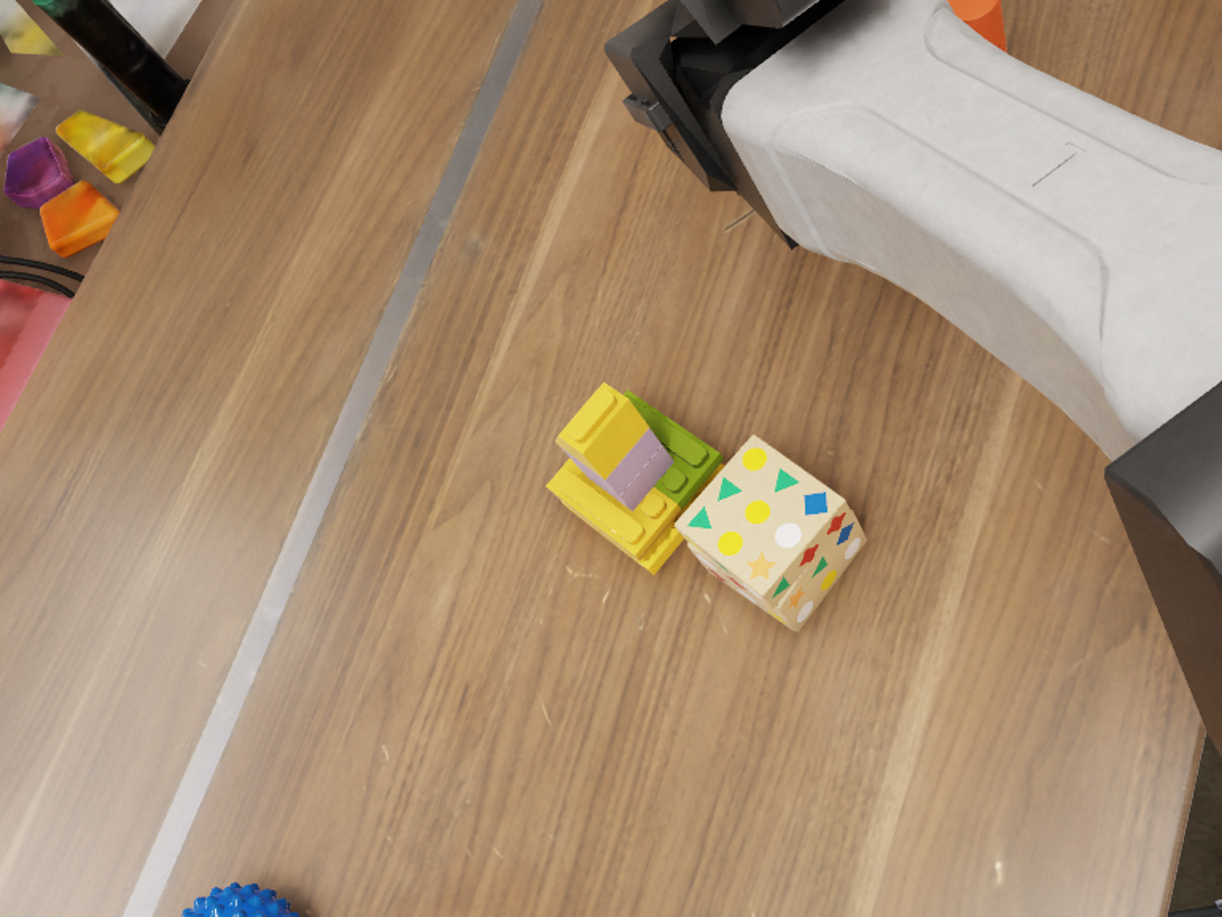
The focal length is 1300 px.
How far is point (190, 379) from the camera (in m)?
0.82
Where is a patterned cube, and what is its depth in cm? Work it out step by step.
Pixel: (732, 534)
Edge pixels: (708, 484), (836, 580)
Size in the image = sqrt((836 - 708)^2 + (580 - 484)^2) = 160 px
Real size: about 7.7 cm
Depth = focal length * real size / size in the image = 1300 * 7.7 / 160 = 62.6 cm
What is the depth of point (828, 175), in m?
0.33
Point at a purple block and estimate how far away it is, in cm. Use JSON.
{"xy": [46, 164], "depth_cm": 111.5}
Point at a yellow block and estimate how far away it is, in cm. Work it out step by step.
Pixel: (118, 142)
Edge pixels: (88, 160), (118, 124)
Size in the image = sqrt((118 - 88)^2 + (160 - 124)^2) = 47 px
Real size: about 4.0 cm
Depth = focal length * real size / size in the image = 1300 * 4.0 / 47 = 110.6 cm
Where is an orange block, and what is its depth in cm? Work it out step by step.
Pixel: (73, 215)
Edge pixels: (47, 238), (107, 200)
Size in the image = sqrt((107 - 47)^2 + (238 - 200)^2) = 71 px
Real size: about 6.1 cm
Depth = focal length * real size / size in the image = 1300 * 6.1 / 71 = 111.7 cm
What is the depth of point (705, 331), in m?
0.70
